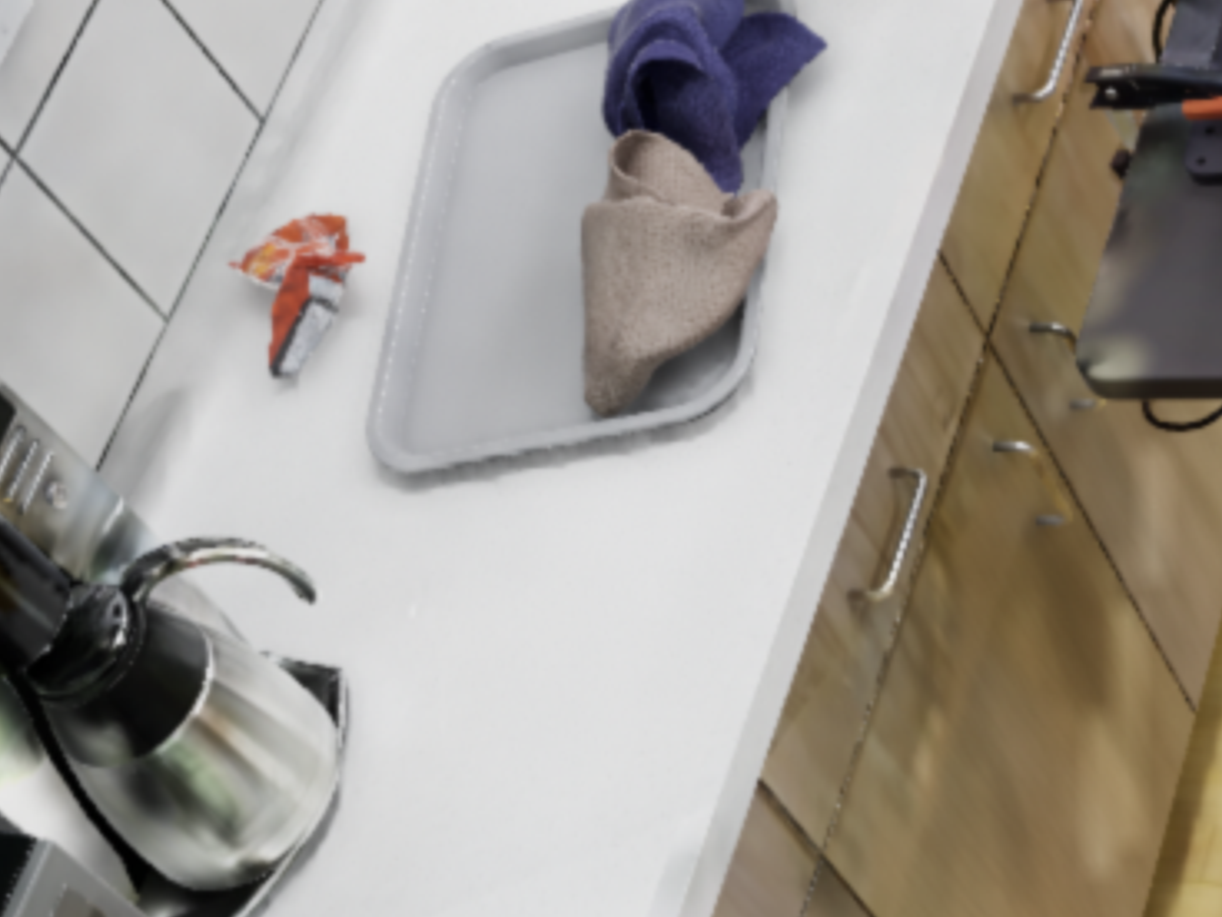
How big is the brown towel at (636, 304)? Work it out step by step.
Real size: about 18.4 cm
Endpoints: (588, 405), (703, 166)
Size in the image = sqrt((703 - 588)^2 + (405 - 166)^2) = 265 px
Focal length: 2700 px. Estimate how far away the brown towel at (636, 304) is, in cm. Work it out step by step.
Depth = focal length * real size / size in the image = 2700 * 18.4 / 265 = 187.5 cm
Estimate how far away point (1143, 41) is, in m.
2.204
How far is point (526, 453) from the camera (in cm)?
186.4
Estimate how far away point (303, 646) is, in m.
1.865
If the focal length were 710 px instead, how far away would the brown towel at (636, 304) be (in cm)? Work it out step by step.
Depth = focal length * real size / size in the image = 710 * 18.4 / 265 = 49.3 cm
